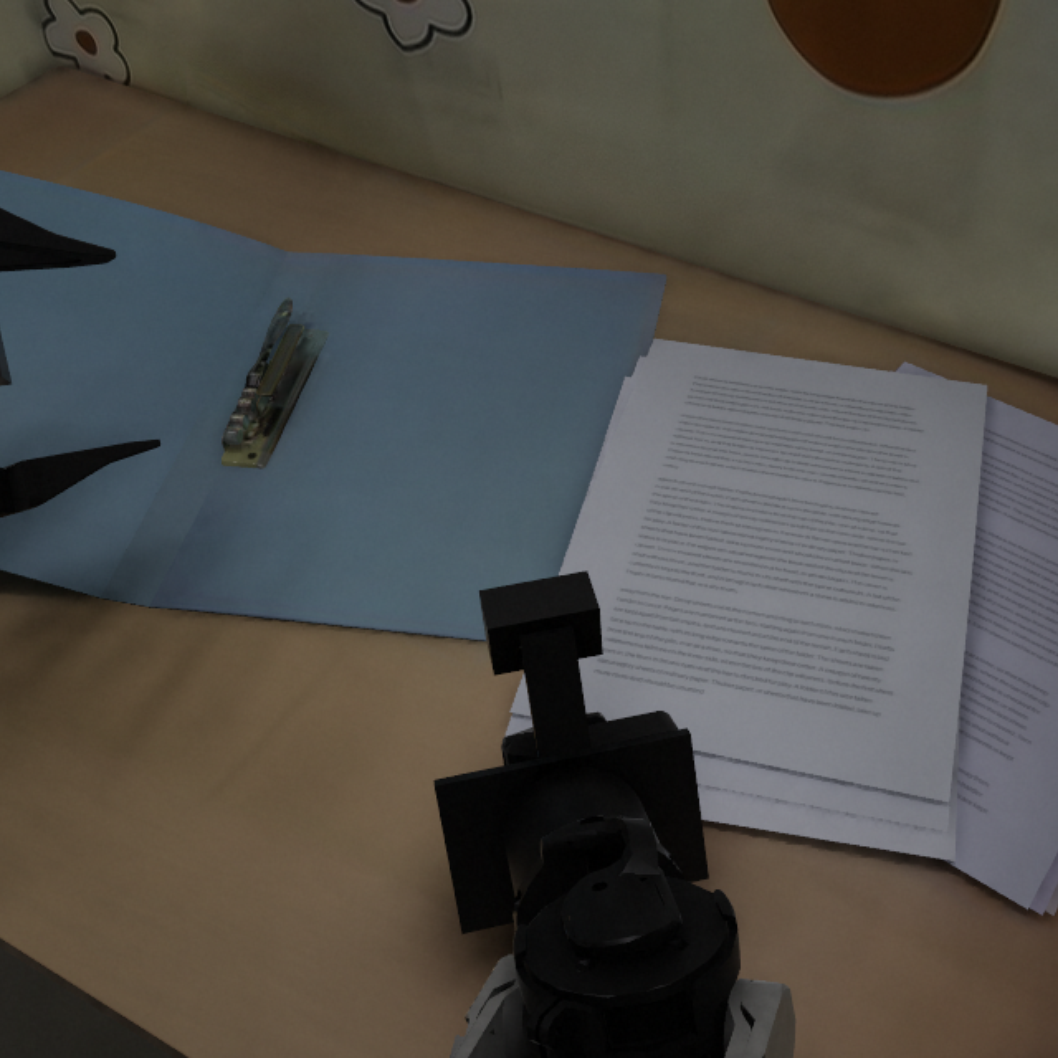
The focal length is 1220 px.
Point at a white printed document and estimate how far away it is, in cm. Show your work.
Location: (774, 514)
Opposite edges: (573, 538), (970, 593)
Size in the image = sqrt((970 - 573)^2 + (593 - 538)^2) = 401 px
True size ≈ 21.0 cm
Depth = focal length * true size / size in the image = 1220 * 21.0 / 401 = 63.9 cm
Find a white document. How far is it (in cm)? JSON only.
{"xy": [857, 825], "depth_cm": 55.2}
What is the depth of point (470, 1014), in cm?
36.2
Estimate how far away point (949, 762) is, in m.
0.56
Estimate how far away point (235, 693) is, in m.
0.61
